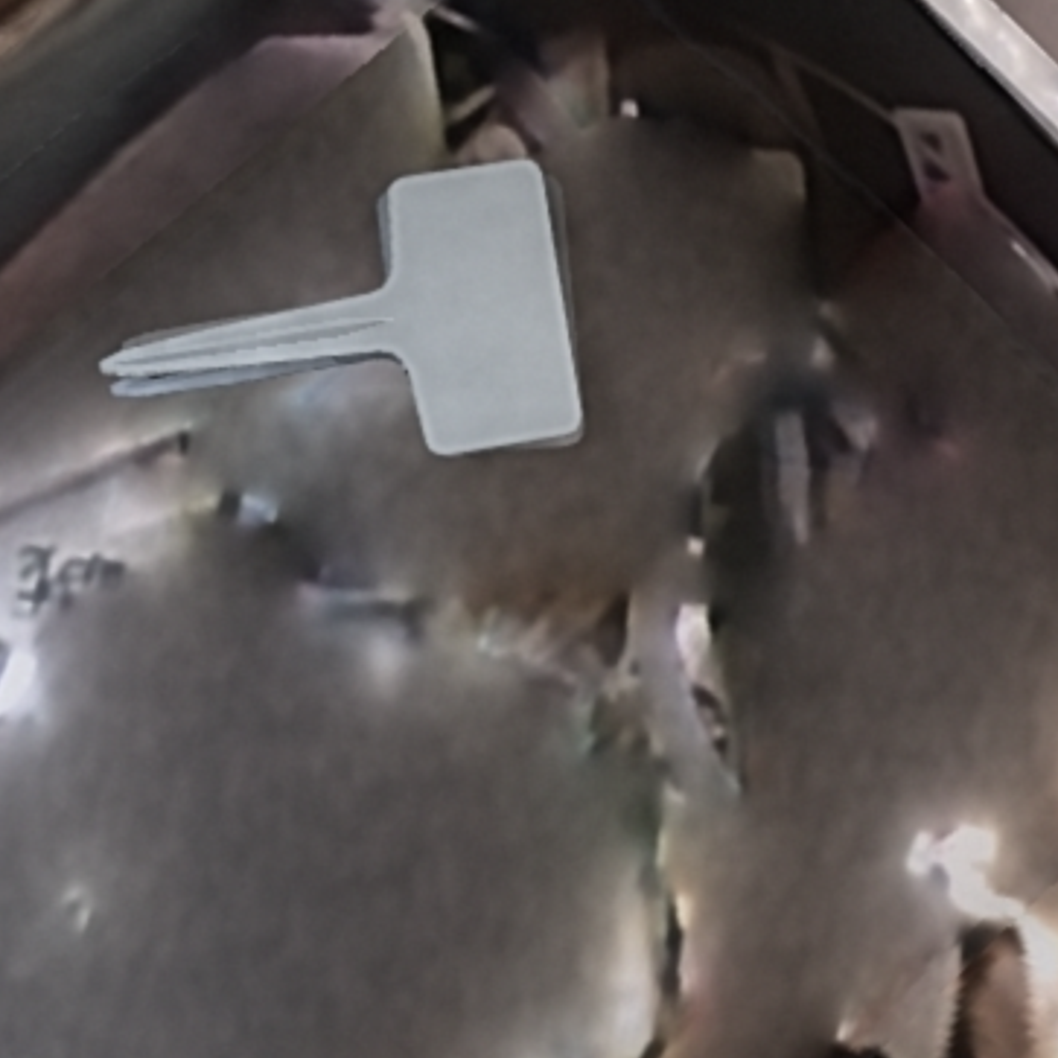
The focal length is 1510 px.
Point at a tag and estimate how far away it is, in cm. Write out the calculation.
Location: (511, 368)
Opposite edges: (102, 370), (562, 293)
Span in pixels = √((562 - 102)² + (370 - 293)²) = 466 px
Physical span ≈ 10.0 cm
Distance = focal length · physical span / span in pixels = 1510 · 10.0 / 466 = 32.4 cm
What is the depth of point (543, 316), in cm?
33.1
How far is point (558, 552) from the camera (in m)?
0.332
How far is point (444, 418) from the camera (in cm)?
32.6
